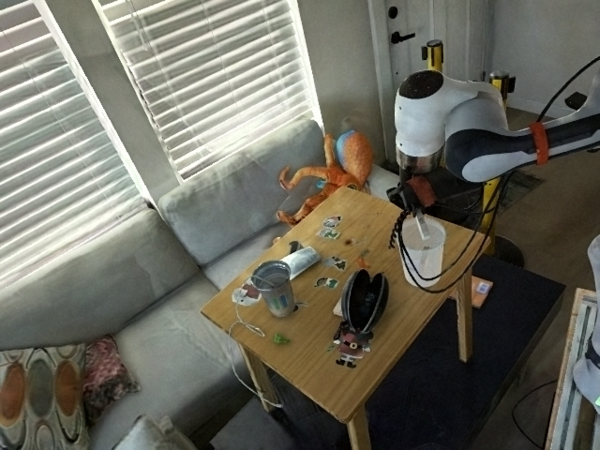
**closer one? the mottled cushion @ (99, 376) / the barrier post @ (436, 51)**
mottled cushion

**Depth-wise, the plush octopus @ (354, 165) or the black oval case @ (352, 304): which comes first?**
black oval case

**Say the depth of the metal tumbler @ (277, 302). (Unit: meters) Leave out the unit.**
1.07

**From the camera's point of view, is the spot at pixel (334, 20) or the spot at pixel (487, 346) farther away?**
spot at pixel (334, 20)

**which is deeper the spot at pixel (115, 302) or the spot at pixel (165, 394)**
spot at pixel (115, 302)

